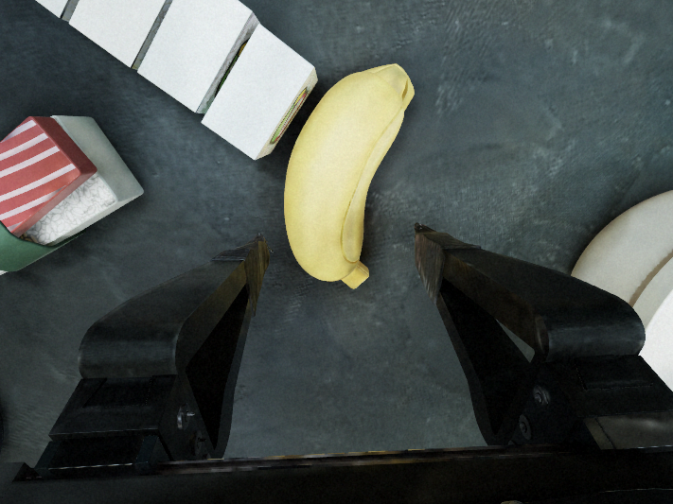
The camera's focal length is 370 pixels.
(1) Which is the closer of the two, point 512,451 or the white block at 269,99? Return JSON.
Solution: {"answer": "point 512,451"}
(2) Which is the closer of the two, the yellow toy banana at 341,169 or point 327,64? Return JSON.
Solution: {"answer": "yellow toy banana at 341,169"}
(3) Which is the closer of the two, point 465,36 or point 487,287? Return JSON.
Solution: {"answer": "point 487,287"}
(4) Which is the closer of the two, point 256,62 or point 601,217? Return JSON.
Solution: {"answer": "point 256,62"}
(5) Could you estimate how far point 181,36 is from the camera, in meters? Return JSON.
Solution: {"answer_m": 0.112}
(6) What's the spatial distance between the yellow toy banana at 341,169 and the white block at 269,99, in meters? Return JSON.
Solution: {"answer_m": 0.032}
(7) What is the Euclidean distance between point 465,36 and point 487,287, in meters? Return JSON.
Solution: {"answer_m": 0.108}
